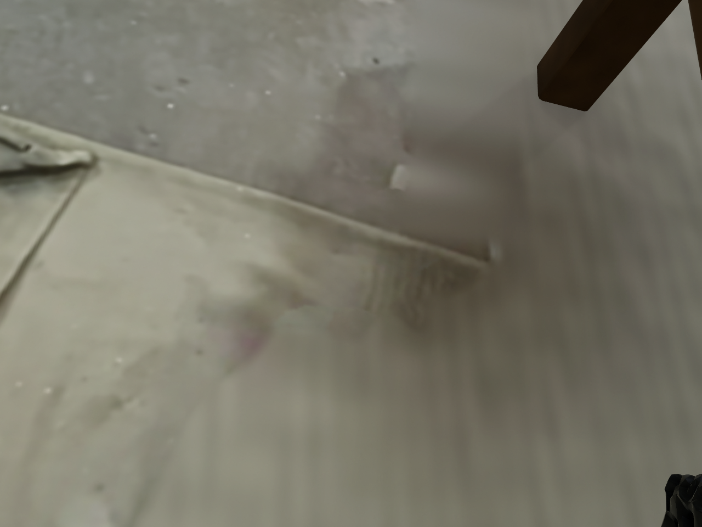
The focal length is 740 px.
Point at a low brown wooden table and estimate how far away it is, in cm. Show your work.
Location: (597, 59)
Endpoints: (571, 15), (627, 63)
Size in pixels = sqrt((627 - 571)^2 + (63 - 15)^2) = 74 px
Real size ≈ 4.9 cm
Depth = focal length * real size / size in pixels = 740 * 4.9 / 74 = 49.0 cm
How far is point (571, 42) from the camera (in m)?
0.49
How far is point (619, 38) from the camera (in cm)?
47.5
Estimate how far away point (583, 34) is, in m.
0.48
